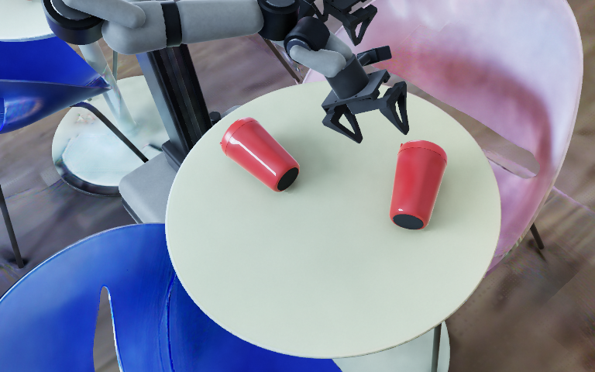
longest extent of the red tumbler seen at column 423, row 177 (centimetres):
14
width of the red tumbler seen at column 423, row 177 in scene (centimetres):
8
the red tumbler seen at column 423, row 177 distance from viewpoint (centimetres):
104
